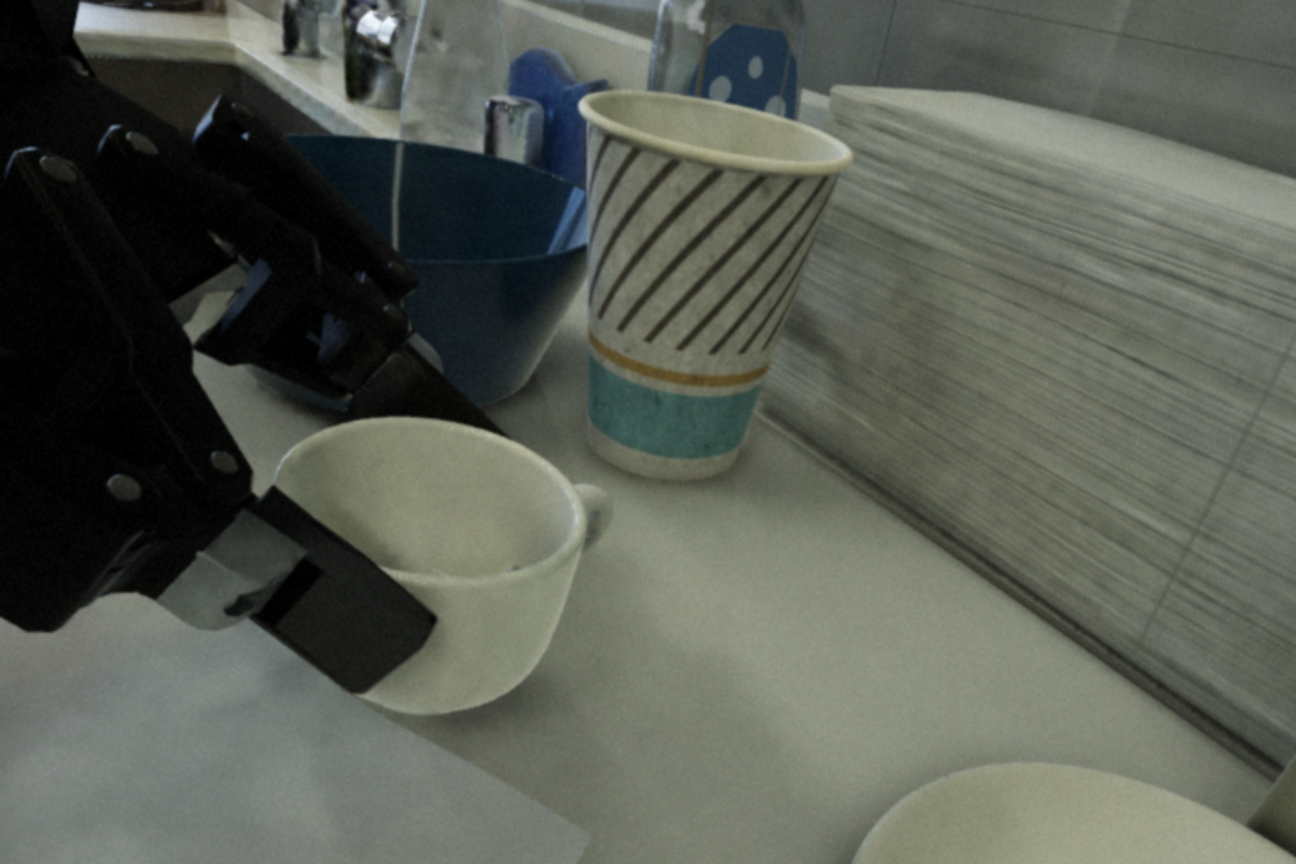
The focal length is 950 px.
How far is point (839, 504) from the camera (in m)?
0.346
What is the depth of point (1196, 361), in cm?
25.9
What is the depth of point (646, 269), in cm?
29.6
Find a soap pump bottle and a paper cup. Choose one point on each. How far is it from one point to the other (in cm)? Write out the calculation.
Soap pump bottle: at (456, 31), depth ≈ 66.2 cm
Paper cup: at (693, 359), depth ≈ 31.2 cm
Gap in the image plane ≈ 33.4 cm
Depth gap = 66.2 − 31.2 = 35.0 cm
Straight-line distance = √(gap in the image plane² + depth gap²) = √(33.4² + 35.0²) = 48.4 cm
